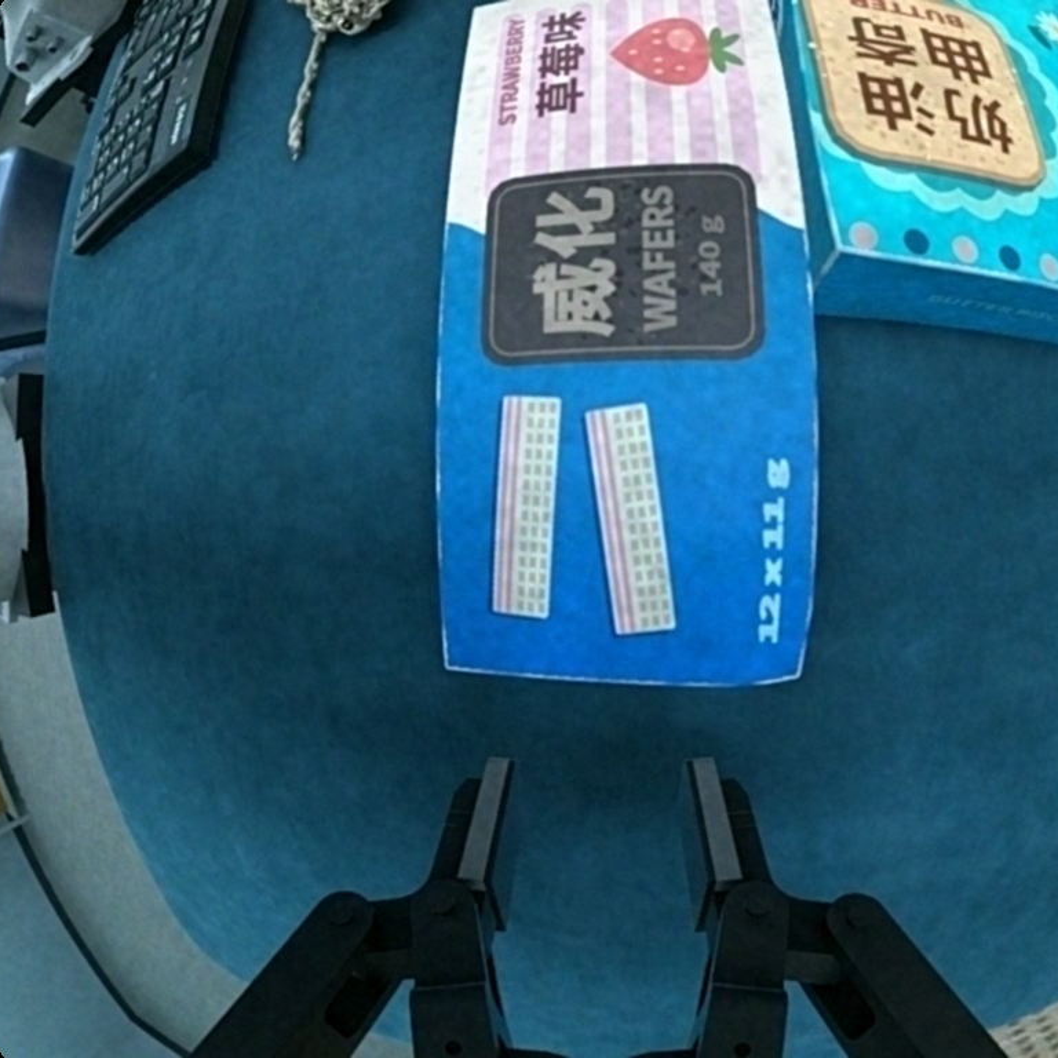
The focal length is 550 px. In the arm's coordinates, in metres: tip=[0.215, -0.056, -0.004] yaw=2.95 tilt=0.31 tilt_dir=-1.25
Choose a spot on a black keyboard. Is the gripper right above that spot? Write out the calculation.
Black keyboard: at (139, 117)
Spot straight below the gripper: (632, 697)
Offset right in the image ≈ -0.286 m
Offset up in the image ≈ 0.301 m
Image right, in the arm's axes = (cos(yaw), sin(yaw)) = (cos(2.95), sin(2.95)) = (-0.982, 0.190)
Image up, in the arm's axes = (-sin(yaw), cos(yaw)) = (-0.190, -0.982)
Move = offset right × image right + offset up × image up = -0.286 × (-0.982, 0.190) + 0.301 × (-0.190, -0.982) = (0.224, -0.350) m
Target = tip + move = (0.215, -0.056) + (0.224, -0.350) = (0.439, -0.406) m
Distance to move = √(0.224² + (-0.350)²) = 0.416 m
Lined up (within 0.02 m)? 0.416 ≥ 0.02, so no
